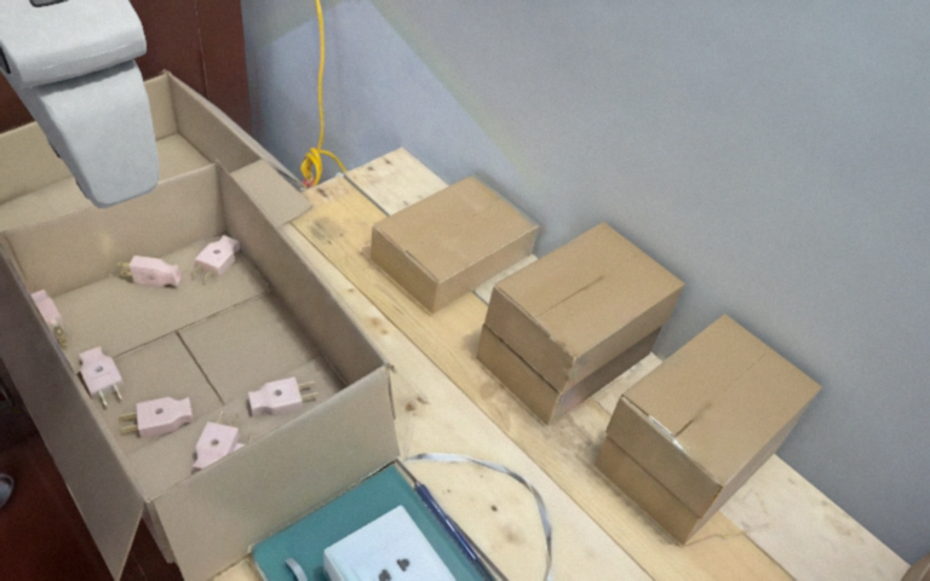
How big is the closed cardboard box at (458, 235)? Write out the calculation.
Actual size ≈ 15.3 cm
Edge pixels: (390, 277), (511, 203)
Apparent size = √((511 − 390)² + (277 − 203)²) = 142 px
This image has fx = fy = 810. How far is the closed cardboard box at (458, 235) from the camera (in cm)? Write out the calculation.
Depth = focal length × actual size ÷ apparent size = 810 × 15.3 ÷ 142 = 87.3 cm
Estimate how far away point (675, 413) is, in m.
0.63
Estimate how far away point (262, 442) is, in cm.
58.6
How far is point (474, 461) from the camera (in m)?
0.70
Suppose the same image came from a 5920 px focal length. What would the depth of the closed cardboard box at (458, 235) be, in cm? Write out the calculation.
Depth = focal length × actual size ÷ apparent size = 5920 × 15.3 ÷ 142 = 637.9 cm
